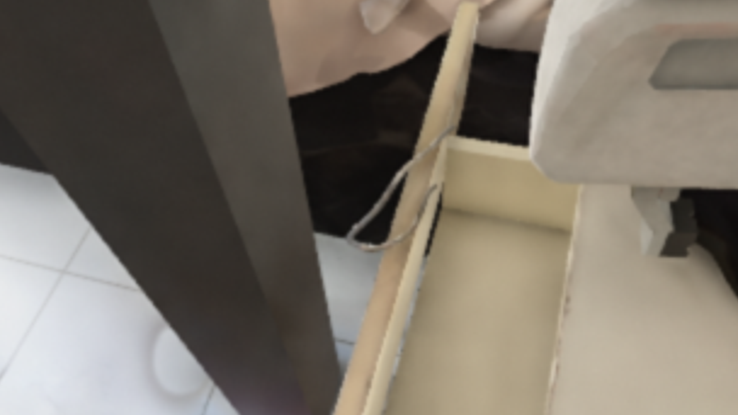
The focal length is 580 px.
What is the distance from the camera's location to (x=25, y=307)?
117.3 cm

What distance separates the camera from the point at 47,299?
46.56 inches

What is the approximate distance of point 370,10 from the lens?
2.041 feet

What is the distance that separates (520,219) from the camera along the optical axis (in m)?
0.47

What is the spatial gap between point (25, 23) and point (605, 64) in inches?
11.21

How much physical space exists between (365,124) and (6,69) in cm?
53.9

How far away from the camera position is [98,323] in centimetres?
114.8

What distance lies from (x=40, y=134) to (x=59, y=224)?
104.8cm

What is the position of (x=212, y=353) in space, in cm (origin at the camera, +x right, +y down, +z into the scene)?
(-19.9, 18.3, 69.8)

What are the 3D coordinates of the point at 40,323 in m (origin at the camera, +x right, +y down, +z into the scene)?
(-0.693, 0.245, 1.149)

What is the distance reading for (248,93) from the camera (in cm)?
42.0

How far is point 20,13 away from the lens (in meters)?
0.30

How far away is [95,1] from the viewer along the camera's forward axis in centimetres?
28.2

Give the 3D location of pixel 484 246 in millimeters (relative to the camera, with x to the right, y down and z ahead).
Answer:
(87, 33, 465)

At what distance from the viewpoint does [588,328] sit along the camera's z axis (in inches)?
11.98
